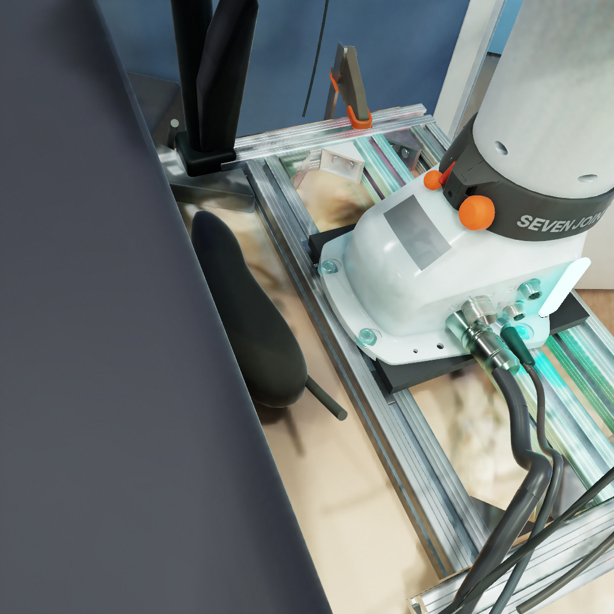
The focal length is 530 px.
Which is at less depth: point [119, 377] or point [493, 488]?
Answer: point [119, 377]
the camera and point [262, 45] more than 50cm apart? Reply YES or NO.
Answer: YES
Tell me how far it is between point [448, 403] and point [523, 509]. Use centimetres. Number only.
Answer: 16.1
Is it point [396, 506] or point [523, 509] that's farther from the camera?
Answer: point [396, 506]
how far away is point [358, 334] from the camera in this shot
Use centimetres. Number only.
Answer: 43.6
In this picture, how far from the camera is point [448, 403], in centimetres? Number only.
Answer: 46.7
